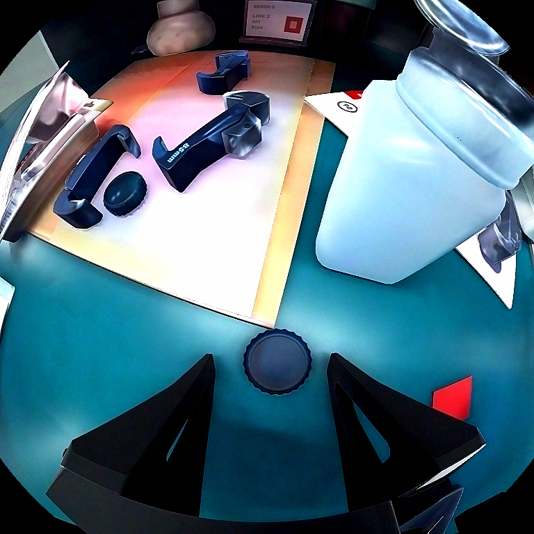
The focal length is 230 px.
Q: How far vertically does the package at (x=81, y=97) sit from the gripper's forward line, in the gripper's own frame?
A: Should be 188mm up.
Q: What's the image-vertical offset of the point at (x=221, y=222) from the gripper's line in the wrist camera?
A: Looks like 59mm up.
Q: how far is the package at (x=81, y=97) off the gripper centerline, left or right?
A: 178mm to the left, more or less.
Q: Using the camera on my hand, how far up or down is the point at (x=143, y=225) from where I point?
A: That's 59mm up, gripper frame.
Q: Given the gripper's current pointing direction, how far ahead of the fingertips is the package at (x=81, y=97)?
A: Estimated 96mm.
